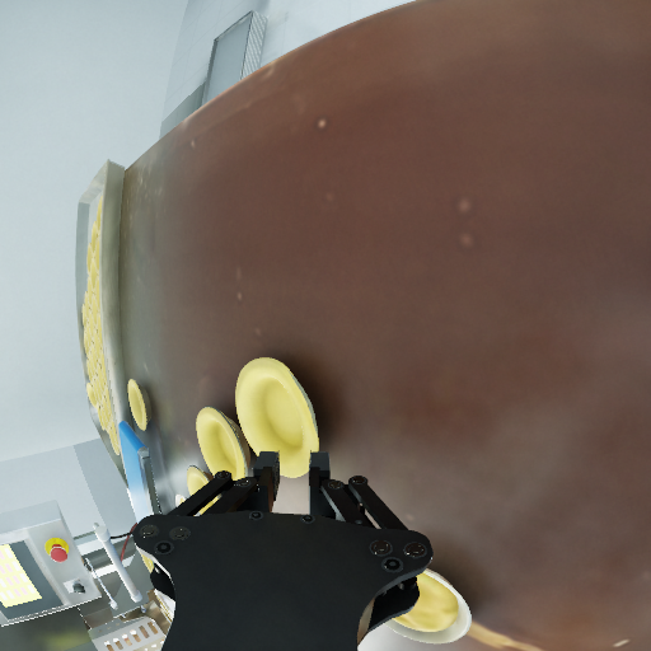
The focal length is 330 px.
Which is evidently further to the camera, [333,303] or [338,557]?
[333,303]

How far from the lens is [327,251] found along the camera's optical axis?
17.1 centimetres

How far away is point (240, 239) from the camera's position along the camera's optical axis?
0.22 metres

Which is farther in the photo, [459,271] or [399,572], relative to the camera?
[459,271]

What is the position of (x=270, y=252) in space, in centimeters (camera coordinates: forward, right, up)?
(20.1, -3.5, 4.6)

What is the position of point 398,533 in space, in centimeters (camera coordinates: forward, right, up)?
(8.5, 2.2, -6.3)

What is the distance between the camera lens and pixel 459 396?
131 mm

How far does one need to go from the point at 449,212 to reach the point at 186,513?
152mm

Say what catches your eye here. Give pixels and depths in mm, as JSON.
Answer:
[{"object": "grey rectangular panel", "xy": [226, 76], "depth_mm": 1407}, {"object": "pastry shell", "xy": [276, 393], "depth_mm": 209}, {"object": "blue conveyor", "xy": [132, 439], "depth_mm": 394}]

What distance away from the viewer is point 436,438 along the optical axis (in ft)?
0.46

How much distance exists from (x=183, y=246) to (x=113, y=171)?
0.983ft

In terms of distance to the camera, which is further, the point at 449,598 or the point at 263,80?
the point at 263,80

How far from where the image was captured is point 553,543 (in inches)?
3.96

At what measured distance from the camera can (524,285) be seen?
0.357 ft

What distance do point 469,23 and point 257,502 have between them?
0.762 ft

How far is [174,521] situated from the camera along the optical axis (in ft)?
0.27

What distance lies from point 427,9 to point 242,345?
24.3cm

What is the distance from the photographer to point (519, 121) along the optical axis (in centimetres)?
9.8
